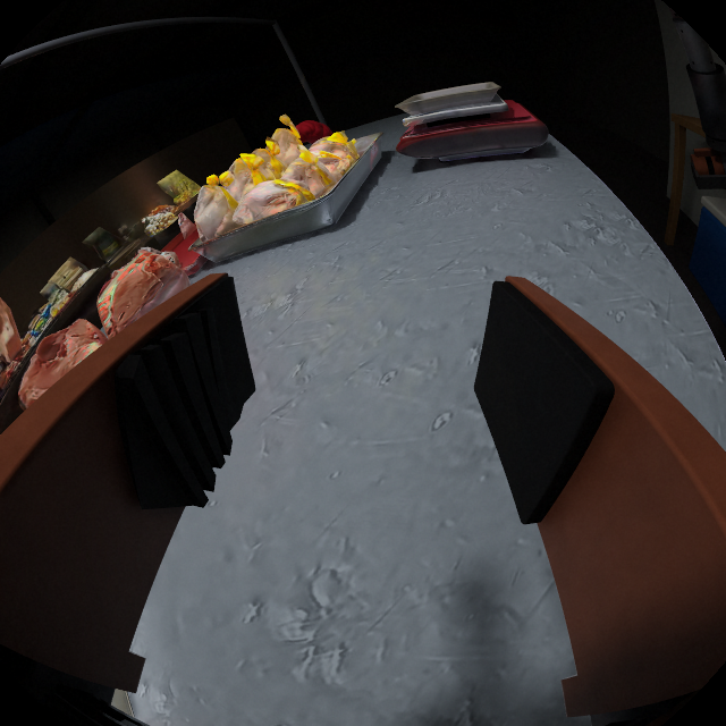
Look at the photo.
**Question:** whats the distance to the spot at column 234, row 477 from the gripper fingers
Report lengths in centimetres.
**Answer:** 23.3 cm

**Question:** What planar nudge makes the fingers point straight at the spot at column 348, row 529 in centimetres?
**Answer:** 1.1 cm left / 15.8 cm down

**Question:** Are the gripper fingertips closer than 10 cm to the spot at column 355, row 343? (Y/N)
**Answer:** N

**Question:** Determine the axial distance between the fingertips and the spot at column 348, row 529. Report lengths in centimetres.
**Answer:** 4.7 cm

